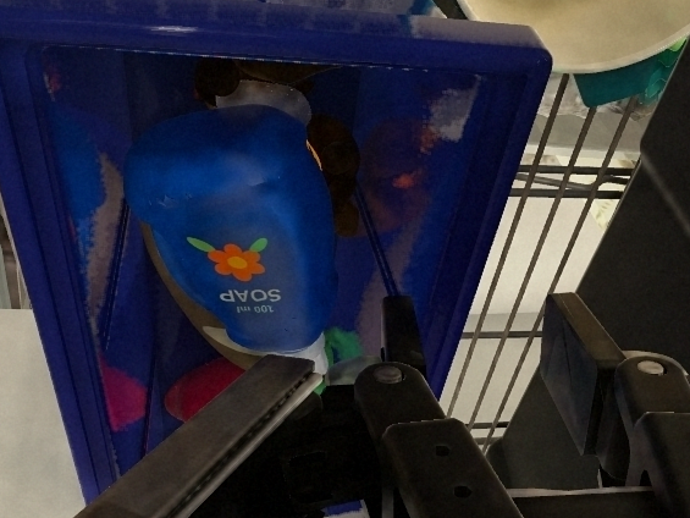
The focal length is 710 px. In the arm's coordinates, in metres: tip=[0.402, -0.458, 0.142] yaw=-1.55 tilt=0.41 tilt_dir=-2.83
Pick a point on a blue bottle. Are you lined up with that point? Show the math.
Blue bottle: at (225, 200)
Where the gripper would land: (365, 14)
Error right in the image ≈ -0.062 m
Error up in the image ≈ -0.024 m
Image right, in the arm's axes = (cos(yaw), sin(yaw)) = (cos(-1.55), sin(-1.55)) = (0.021, -1.000)
Image up, in the arm's axes = (-sin(yaw), cos(yaw)) = (1.000, 0.021)
Move = error right * image right + error up * image up = -0.062 * (0.021, -1.000) + (-0.024) * (1.000, 0.021) = (-0.025, 0.061) m
New position = tip + move = (0.402, -0.458) + (-0.025, 0.061) = (0.377, -0.397) m
Length of the move = sqrt((-0.025)^2 + 0.061^2) = 0.066 m
Lined up (within 0.02 m)? 0.066 >= 0.02, so no
